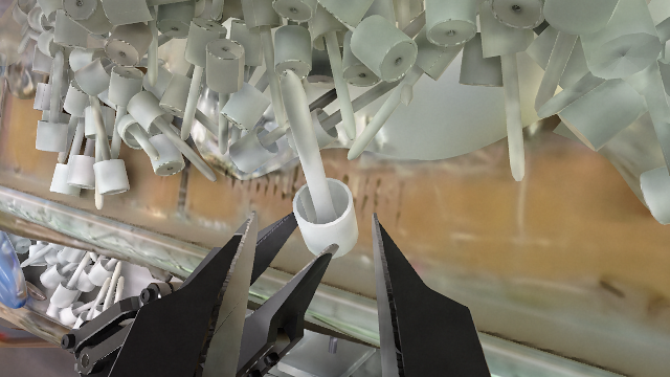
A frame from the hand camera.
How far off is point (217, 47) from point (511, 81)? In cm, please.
14.3 cm
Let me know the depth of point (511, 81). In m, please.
0.186 m
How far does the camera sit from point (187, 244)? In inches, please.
11.1 in
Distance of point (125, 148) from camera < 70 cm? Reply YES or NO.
YES
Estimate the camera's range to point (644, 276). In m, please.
0.182 m
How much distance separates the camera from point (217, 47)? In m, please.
0.236 m
